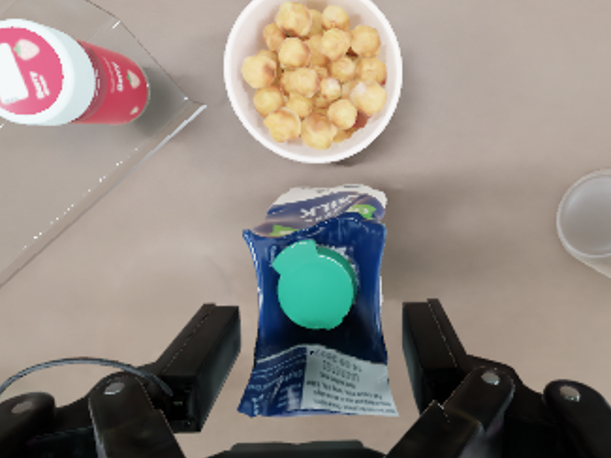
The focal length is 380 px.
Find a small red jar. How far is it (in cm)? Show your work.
Pixel: (123, 91)
Edges: (107, 123), (112, 50)
Span in pixels = sqrt((112 - 107)**2 + (123 - 50)**2) = 73 px
True span ~ 4.8 cm
Depth = focal length * true span / span in pixels = 380 * 4.8 / 73 = 25.0 cm
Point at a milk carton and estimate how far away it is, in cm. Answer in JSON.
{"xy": [307, 361], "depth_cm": 15.5}
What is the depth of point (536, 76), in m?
0.321
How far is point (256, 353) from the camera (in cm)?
14.4
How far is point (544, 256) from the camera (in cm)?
34.7
